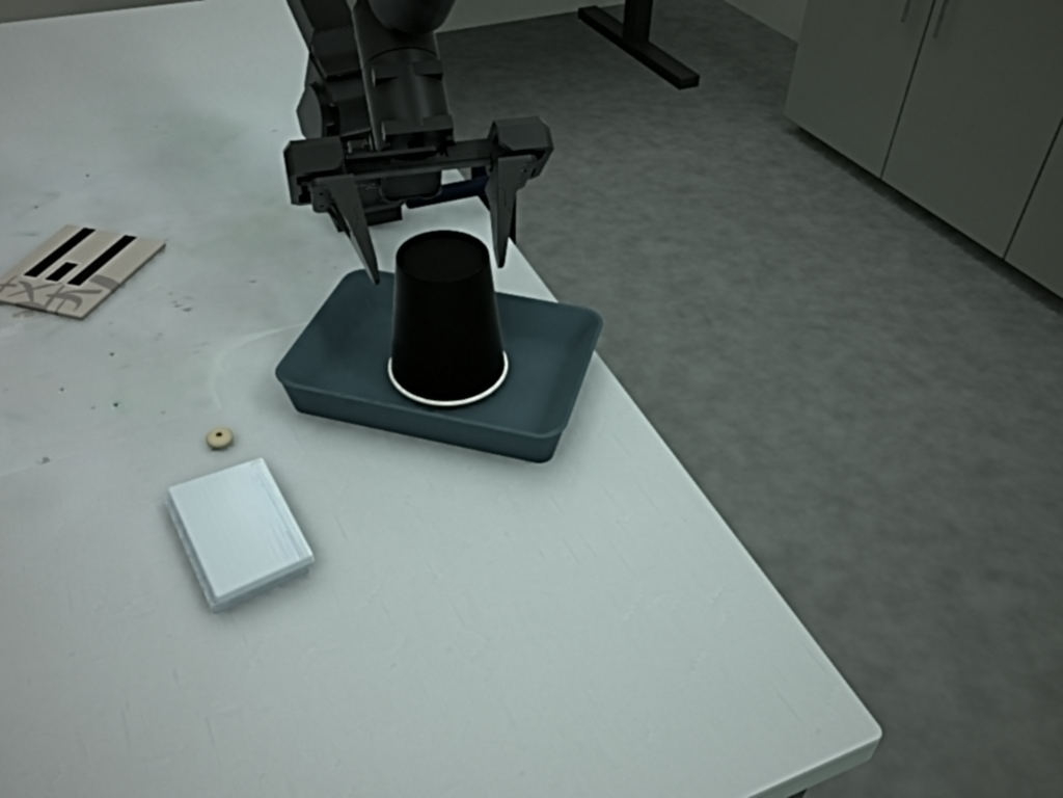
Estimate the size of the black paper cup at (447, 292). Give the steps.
Actual size ~ 12.4 cm
Edge pixels: (447, 229), (447, 406)
Size in the image = 406 - 229 = 177 px
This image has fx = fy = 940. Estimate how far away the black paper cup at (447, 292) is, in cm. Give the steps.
Depth = focal length * actual size / size in the image = 940 * 12.4 / 177 = 65.9 cm
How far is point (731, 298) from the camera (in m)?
2.054
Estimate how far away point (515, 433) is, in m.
0.621
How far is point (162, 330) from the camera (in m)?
0.747
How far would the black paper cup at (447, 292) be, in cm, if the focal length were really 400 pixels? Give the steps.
Depth = focal length * actual size / size in the image = 400 * 12.4 / 177 = 28.0 cm
